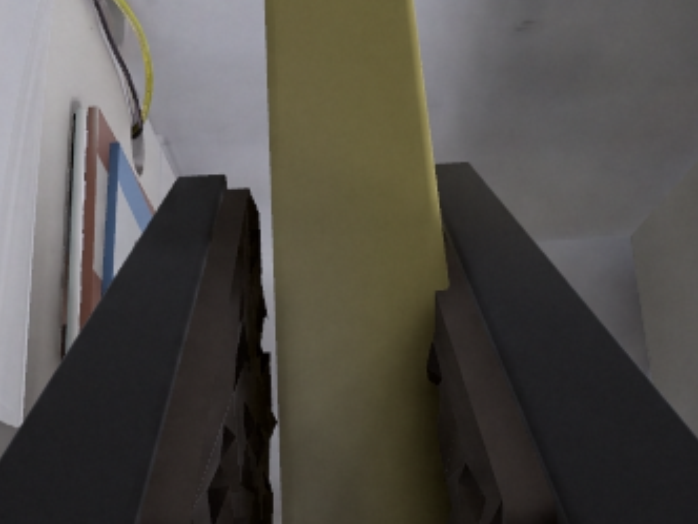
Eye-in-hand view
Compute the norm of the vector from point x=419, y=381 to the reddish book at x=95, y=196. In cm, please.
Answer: 53.4 cm
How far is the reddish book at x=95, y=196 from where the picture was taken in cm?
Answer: 56.4 cm
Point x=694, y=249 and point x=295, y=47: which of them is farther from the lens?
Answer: Point x=694, y=249
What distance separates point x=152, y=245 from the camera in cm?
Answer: 6.4 cm
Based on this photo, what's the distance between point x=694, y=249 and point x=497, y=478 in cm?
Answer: 110.9 cm
